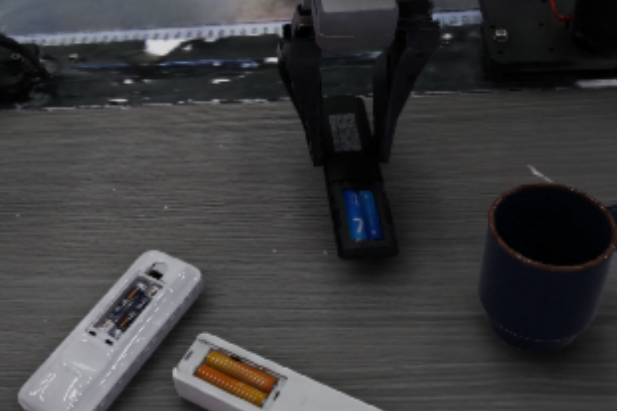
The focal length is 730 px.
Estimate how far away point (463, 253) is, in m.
0.485
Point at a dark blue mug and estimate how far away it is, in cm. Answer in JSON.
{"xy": [534, 271], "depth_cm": 37.2}
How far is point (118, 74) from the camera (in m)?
0.696
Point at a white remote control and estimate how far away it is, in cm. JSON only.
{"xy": [76, 392], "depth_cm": 42.0}
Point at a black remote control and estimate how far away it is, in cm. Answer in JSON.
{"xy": [350, 136], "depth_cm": 53.5}
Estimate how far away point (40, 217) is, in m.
0.565
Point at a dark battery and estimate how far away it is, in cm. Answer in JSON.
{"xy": [104, 326], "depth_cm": 45.2}
